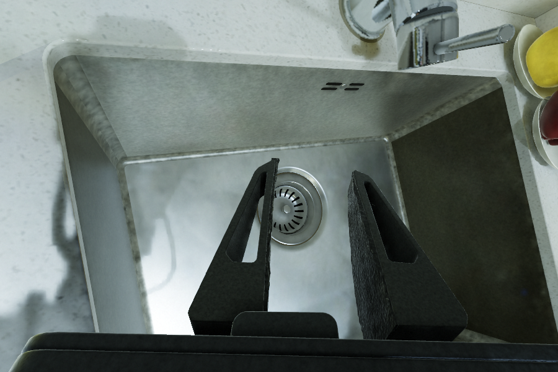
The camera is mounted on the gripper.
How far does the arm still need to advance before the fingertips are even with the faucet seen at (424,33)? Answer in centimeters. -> 14 cm
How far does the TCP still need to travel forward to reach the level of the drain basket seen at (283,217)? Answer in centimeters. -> 25 cm
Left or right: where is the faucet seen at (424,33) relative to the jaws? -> Right
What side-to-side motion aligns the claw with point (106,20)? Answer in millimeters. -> 116 mm to the left
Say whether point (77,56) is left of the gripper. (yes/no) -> Yes
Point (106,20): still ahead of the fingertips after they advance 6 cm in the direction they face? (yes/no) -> Yes
